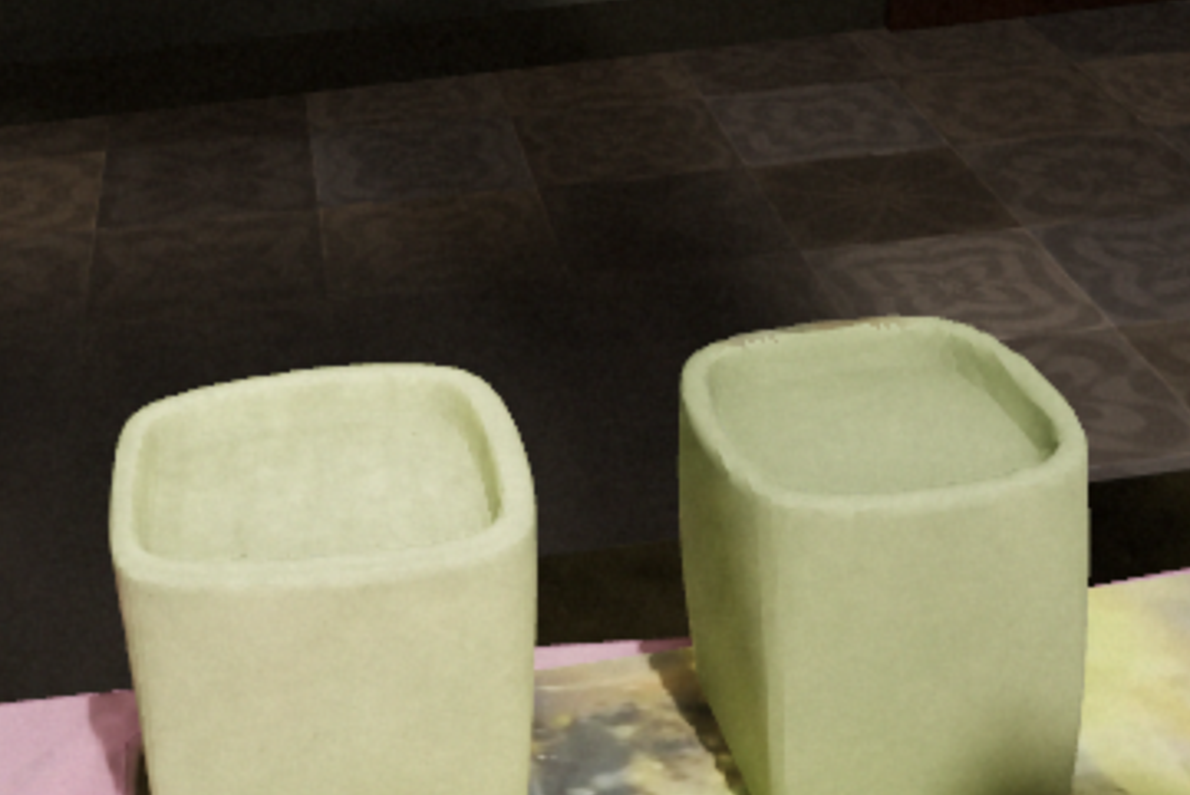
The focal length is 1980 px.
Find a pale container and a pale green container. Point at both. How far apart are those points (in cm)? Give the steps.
Pale container: pixel (271, 618), depth ~ 38.4 cm
Pale green container: pixel (891, 443), depth ~ 43.6 cm
Gap in the image plane ~ 13.2 cm
Depth gap = 43.6 - 38.4 = 5.2 cm
Distance = sqrt(gap in the image plane**2 + depth gap**2) = sqrt(13.2**2 + 5.2**2) = 14.2 cm
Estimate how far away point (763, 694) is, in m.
0.42
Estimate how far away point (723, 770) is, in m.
0.47
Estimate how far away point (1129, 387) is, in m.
2.11
